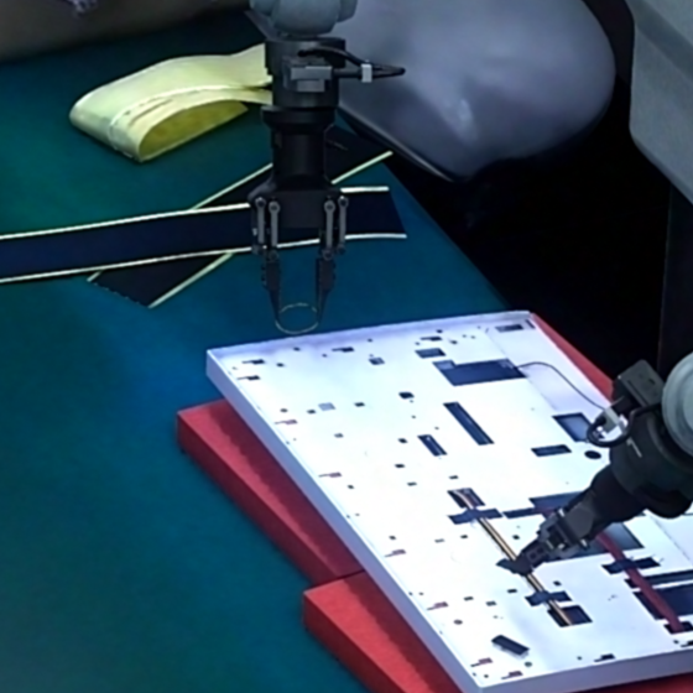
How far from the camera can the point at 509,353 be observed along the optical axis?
13.989ft

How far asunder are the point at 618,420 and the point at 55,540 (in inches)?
25.79

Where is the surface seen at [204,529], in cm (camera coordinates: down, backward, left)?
(16.6, -410.2, 12.9)

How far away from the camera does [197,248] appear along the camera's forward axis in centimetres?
451.7

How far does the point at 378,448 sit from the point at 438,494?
0.291ft

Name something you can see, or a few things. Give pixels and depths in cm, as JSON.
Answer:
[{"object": "curled yellow strip", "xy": [194, 107], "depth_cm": 477.2}, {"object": "black strip", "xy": [155, 286], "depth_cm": 445.7}]

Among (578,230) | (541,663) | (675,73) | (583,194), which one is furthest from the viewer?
(583,194)

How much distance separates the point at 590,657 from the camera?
12.551ft

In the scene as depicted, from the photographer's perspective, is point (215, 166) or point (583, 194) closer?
point (215, 166)

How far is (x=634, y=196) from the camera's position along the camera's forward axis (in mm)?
5219

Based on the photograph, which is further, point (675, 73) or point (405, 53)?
point (405, 53)

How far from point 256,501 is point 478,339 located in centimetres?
31.2

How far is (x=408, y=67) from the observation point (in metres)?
4.962

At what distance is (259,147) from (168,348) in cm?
40.9

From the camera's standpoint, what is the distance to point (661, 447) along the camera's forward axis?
12.013 ft

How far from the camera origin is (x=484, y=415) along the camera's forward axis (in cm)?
415.3

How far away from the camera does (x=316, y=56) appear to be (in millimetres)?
4123

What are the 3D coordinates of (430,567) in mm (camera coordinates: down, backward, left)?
(192, -3920, -73)
